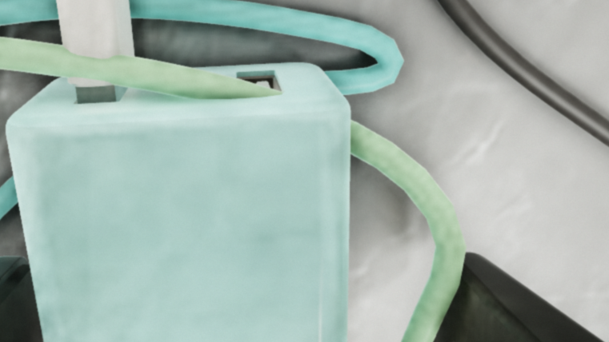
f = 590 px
Q1. Is my end effector aligned on the black cable @ <467, 21> inside 2cm?
a) Yes b) No
A1. b

Q2. How far in front of the tool tip does the black cable @ <467, 21> sit along the tool axis, ignoring sideways offset?
a) 1.7cm b) 2.8cm
A2. a

